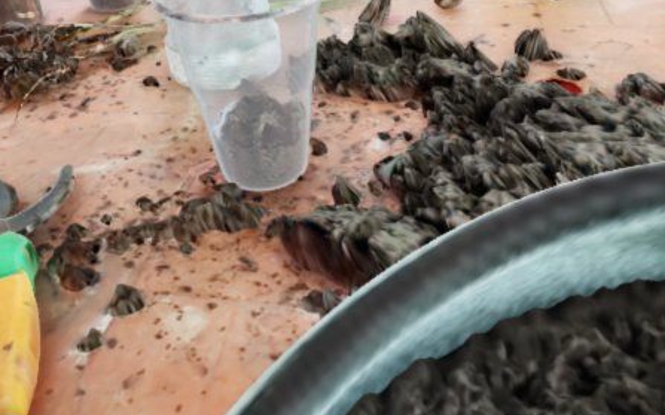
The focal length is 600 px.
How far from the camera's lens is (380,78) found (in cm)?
35.3

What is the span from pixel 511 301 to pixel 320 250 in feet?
0.332

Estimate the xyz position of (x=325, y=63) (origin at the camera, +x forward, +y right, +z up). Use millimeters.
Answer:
(385, -5, 93)

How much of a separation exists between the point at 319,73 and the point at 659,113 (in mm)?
183

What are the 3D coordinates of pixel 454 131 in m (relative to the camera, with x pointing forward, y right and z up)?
(0.302, 0.061, 0.038)

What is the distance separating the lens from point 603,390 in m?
0.139

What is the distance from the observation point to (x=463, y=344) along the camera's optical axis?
0.486ft

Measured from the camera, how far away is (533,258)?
11.7cm

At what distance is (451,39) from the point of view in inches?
15.11

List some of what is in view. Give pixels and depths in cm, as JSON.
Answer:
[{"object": "clear plastic cup", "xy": [216, 27], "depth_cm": 22.4}]

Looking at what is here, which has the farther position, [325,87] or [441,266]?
[325,87]

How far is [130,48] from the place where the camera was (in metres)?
0.407

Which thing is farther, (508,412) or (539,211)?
(508,412)

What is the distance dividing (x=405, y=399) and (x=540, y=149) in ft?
0.500

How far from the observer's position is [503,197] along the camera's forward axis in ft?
0.780

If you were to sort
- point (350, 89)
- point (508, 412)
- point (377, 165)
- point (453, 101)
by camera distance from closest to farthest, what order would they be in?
point (508, 412), point (377, 165), point (453, 101), point (350, 89)

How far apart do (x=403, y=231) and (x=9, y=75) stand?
1.010ft

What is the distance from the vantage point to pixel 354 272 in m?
0.228
